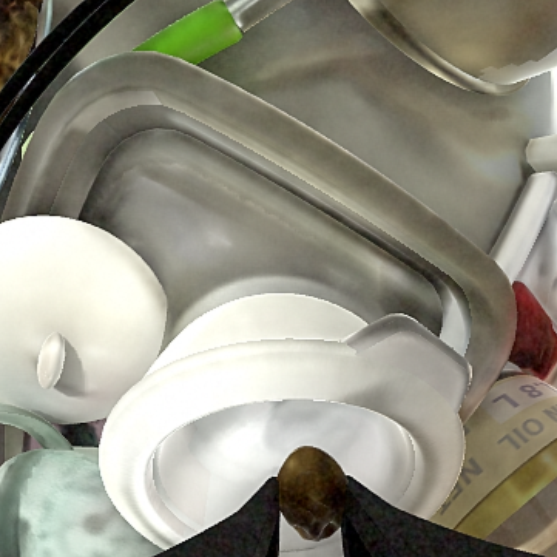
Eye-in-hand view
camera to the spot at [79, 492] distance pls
Maybe 97 mm.
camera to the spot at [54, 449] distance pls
Maybe 119 mm.
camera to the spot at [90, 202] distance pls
Maybe 123 mm.
